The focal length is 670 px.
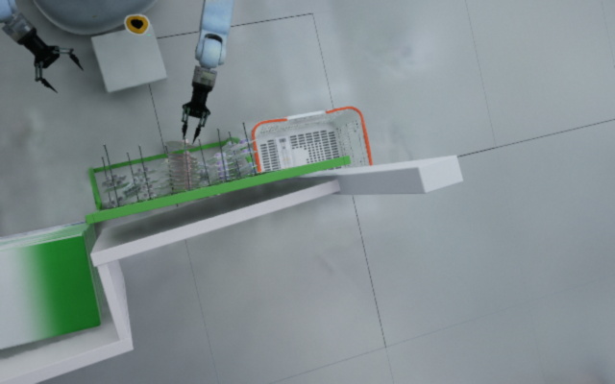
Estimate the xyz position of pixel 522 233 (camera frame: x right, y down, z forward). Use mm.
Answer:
(1092, 213, 3416)

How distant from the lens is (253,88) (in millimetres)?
3034

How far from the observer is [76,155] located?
2.818m

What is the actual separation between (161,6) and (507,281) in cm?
212.5

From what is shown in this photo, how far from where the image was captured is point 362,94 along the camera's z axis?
318.2 centimetres

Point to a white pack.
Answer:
(285, 157)

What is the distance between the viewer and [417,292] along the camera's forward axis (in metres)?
3.248

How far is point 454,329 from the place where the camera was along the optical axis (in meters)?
3.301

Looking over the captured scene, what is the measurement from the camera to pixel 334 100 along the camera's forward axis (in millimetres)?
3143

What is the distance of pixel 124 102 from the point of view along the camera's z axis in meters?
2.876

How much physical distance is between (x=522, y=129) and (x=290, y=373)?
5.517ft

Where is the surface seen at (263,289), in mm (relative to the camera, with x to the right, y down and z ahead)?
(-198, 441, 3036)

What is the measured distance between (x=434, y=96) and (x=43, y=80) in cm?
189.3

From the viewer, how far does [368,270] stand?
3.179m

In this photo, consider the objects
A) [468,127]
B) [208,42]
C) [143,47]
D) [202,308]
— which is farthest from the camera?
[468,127]

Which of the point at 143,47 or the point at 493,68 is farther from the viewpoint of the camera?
the point at 493,68

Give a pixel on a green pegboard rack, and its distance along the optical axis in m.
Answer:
(95, 195), 2.447 m

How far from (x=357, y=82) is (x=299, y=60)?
11.85 inches

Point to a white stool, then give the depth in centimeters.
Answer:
(134, 62), 270.9 centimeters

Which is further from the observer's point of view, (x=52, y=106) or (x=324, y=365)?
(x=324, y=365)
